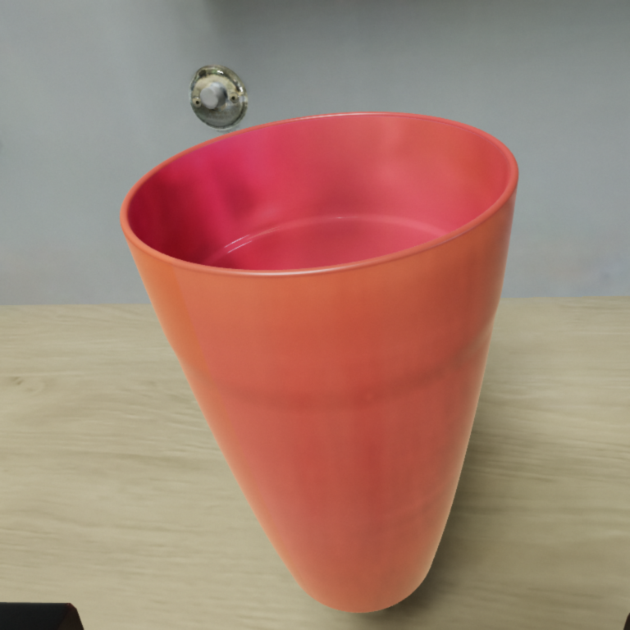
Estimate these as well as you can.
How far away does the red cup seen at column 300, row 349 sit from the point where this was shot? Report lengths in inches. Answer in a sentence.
From where the picture was taken, the red cup seen at column 300, row 349 is about 3.8 inches away.
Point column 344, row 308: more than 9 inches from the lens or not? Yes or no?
no
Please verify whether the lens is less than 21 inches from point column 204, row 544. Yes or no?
yes
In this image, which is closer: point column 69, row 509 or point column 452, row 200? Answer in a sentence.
In this photo, of point column 69, row 509 and point column 452, row 200, the one closer to the camera is point column 452, row 200.
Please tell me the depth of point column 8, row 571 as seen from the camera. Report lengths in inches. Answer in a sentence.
Point column 8, row 571 is at a depth of 10.0 inches.
